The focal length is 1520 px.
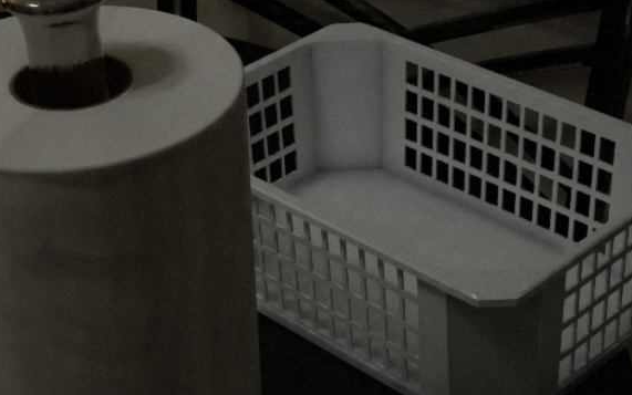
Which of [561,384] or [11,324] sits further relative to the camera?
[561,384]

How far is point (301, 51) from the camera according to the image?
3.260ft

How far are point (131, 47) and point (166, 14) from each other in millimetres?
30

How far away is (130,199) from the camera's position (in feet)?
1.71

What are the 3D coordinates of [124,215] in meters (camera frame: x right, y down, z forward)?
(-0.066, 0.006, 0.524)

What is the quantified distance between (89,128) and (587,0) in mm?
738

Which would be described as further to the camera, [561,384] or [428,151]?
[428,151]

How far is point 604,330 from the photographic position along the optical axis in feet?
2.77

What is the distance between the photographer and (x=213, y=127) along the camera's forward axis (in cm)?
53.4

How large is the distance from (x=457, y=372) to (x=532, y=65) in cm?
50.4

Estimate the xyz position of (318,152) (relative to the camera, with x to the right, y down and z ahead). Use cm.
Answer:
(0.2, -3.1, 103.9)

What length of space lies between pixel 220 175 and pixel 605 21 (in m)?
0.69

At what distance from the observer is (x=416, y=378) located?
853mm

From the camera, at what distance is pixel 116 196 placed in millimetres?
519

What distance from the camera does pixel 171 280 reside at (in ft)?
1.80

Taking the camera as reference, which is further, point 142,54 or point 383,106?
point 383,106

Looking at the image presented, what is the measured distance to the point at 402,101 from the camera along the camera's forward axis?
100.6 centimetres

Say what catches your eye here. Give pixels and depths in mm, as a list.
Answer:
- paper towel holder (71,71): 549 mm
- white plastic basket (401,314): 813 mm
